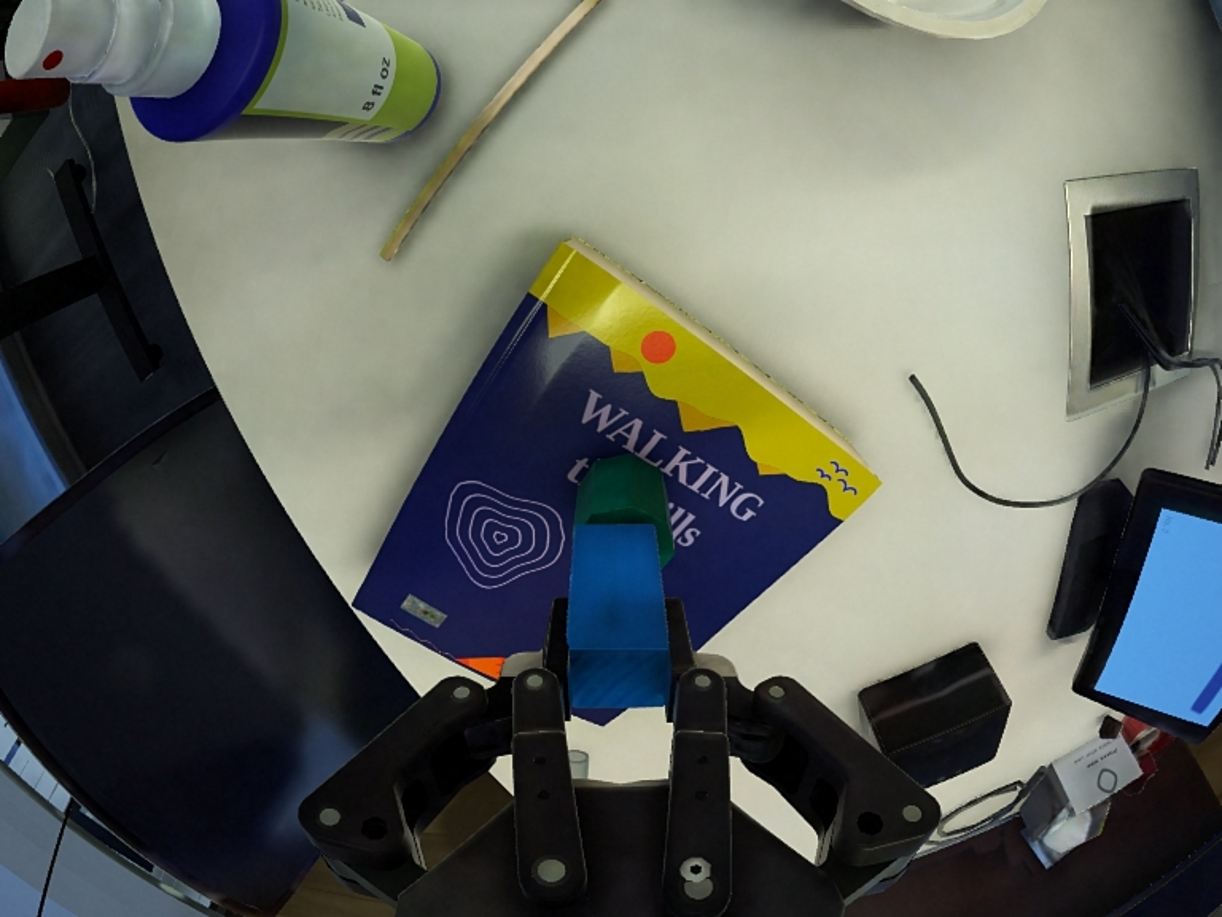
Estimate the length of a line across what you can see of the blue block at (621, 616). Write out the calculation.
Actual size ≈ 2.9 cm
Endpoints: (568, 616), (666, 616)
Apparent size = 666 - 568 = 98 px
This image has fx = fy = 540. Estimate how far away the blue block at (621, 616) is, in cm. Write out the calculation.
Depth = focal length * actual size / apparent size = 540 * 2.9 / 98 = 16.0 cm
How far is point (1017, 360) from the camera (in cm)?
25.4
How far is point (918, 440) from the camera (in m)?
0.281
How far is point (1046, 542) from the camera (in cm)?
32.3
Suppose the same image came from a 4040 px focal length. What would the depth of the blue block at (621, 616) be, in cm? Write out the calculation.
Depth = focal length * actual size / apparent size = 4040 * 2.9 / 98 = 119.6 cm
